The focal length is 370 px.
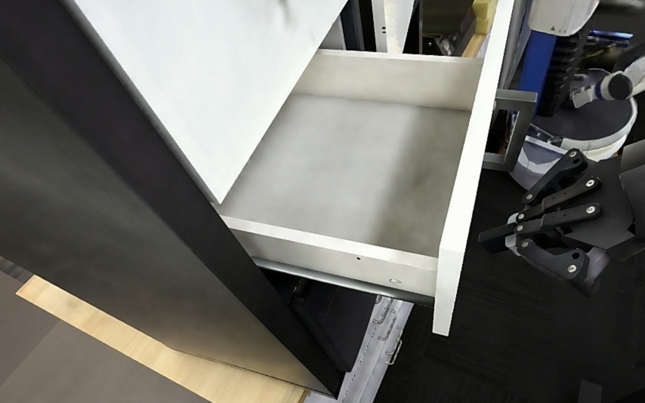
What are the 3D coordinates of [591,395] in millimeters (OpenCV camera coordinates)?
(972, 699, 1164)

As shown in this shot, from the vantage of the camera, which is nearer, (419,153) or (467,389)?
(419,153)

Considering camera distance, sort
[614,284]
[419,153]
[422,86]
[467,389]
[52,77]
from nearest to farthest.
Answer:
[52,77]
[419,153]
[422,86]
[467,389]
[614,284]

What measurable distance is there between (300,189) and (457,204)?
251 mm

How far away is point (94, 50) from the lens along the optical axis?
197mm

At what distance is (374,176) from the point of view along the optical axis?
453 millimetres

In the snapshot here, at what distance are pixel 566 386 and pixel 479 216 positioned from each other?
2.871 ft

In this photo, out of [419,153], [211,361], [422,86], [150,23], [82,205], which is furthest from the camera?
[211,361]

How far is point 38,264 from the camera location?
494mm

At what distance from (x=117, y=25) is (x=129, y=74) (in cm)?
2.2

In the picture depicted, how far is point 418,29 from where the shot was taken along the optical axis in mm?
833

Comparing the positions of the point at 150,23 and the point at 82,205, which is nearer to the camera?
the point at 150,23

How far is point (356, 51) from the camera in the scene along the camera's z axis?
506 mm

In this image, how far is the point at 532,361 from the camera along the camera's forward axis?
135.7cm

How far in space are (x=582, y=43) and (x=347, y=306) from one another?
1.596 m

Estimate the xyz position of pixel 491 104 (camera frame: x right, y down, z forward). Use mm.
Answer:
(139, -78, 297)

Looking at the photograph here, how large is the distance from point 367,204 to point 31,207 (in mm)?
295

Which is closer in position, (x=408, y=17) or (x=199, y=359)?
(x=408, y=17)

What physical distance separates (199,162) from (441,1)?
3.994 feet

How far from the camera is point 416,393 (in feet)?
4.575

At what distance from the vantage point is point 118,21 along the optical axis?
0.202 metres

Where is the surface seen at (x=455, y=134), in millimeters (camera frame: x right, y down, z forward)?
(173, -84, 468)

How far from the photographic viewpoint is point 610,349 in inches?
51.48
